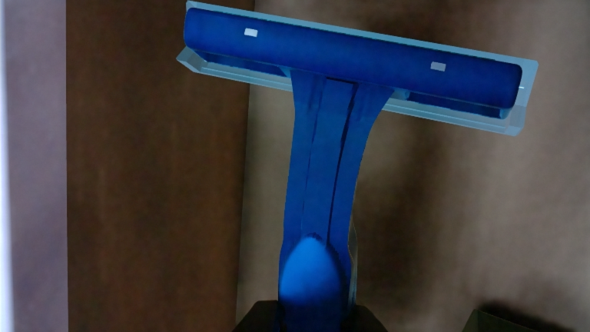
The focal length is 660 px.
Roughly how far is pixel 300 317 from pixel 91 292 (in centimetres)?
4.6

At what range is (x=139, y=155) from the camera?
127 mm

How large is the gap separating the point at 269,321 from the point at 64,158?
43 mm

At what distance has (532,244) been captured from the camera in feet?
0.576

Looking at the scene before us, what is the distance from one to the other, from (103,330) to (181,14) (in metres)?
0.065

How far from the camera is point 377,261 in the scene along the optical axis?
0.616 ft

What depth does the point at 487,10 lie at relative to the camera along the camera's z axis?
0.538 feet

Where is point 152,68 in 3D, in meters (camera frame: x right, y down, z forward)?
(-0.028, -0.019, 0.127)

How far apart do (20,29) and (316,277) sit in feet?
0.170

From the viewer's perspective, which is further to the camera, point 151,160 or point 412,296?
point 412,296

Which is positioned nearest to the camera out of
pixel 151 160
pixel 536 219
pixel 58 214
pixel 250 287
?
pixel 58 214

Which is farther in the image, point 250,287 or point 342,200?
point 250,287

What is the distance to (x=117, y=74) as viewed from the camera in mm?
115

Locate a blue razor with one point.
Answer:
(336,81)

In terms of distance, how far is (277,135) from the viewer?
186mm

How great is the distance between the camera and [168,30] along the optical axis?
131 millimetres

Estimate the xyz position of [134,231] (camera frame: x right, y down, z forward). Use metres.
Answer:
(-0.032, 0.013, 0.130)

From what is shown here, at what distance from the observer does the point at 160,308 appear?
0.148 metres
